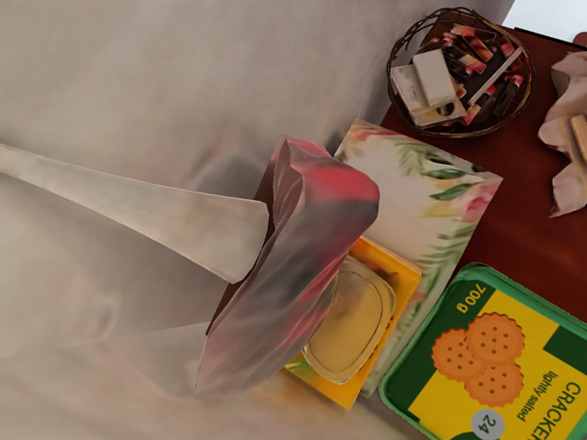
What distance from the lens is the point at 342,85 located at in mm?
540

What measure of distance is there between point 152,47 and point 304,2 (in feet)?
0.594

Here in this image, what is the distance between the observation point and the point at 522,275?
0.556 meters

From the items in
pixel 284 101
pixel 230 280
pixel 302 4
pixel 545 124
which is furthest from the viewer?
pixel 545 124

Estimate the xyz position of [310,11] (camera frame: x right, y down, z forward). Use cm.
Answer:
(1.7, -20.1, 39.7)

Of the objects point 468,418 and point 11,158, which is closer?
point 11,158

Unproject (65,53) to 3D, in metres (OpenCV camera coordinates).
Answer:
(-0.121, -0.088, 0.218)

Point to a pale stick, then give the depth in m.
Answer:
(511, 60), 0.547 m

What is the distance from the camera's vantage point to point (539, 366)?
0.444 meters

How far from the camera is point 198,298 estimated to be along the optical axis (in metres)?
0.475

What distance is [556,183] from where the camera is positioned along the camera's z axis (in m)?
0.546

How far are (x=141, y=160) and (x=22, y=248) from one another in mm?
96

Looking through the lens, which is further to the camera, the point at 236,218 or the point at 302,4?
the point at 302,4

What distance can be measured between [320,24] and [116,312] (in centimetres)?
34.2

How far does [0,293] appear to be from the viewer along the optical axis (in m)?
0.251

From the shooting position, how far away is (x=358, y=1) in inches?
18.55

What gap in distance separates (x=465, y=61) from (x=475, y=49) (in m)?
0.022

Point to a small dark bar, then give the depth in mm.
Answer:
(451, 66), 580 mm

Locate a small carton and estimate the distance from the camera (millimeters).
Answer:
[452,111], 564 millimeters

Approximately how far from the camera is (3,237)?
236 mm
